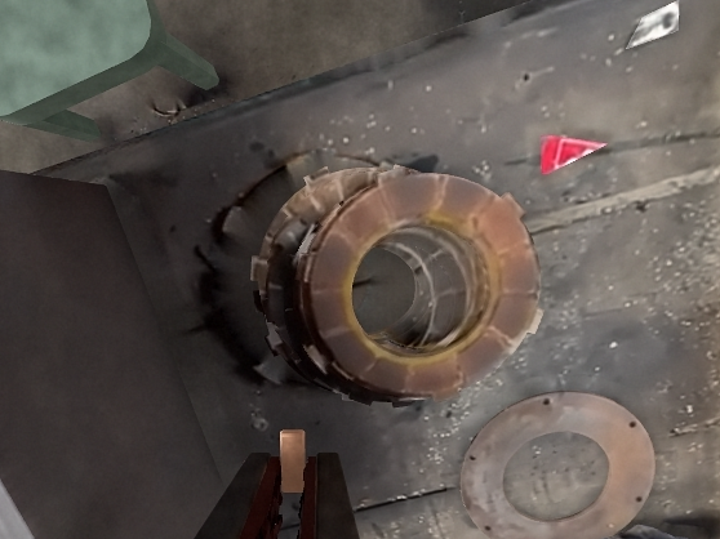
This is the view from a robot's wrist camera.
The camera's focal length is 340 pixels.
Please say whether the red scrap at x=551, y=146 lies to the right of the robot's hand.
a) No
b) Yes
b)
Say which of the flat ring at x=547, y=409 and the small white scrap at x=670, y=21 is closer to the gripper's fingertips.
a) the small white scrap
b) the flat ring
b)
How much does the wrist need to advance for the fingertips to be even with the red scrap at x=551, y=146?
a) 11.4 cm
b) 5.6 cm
b)
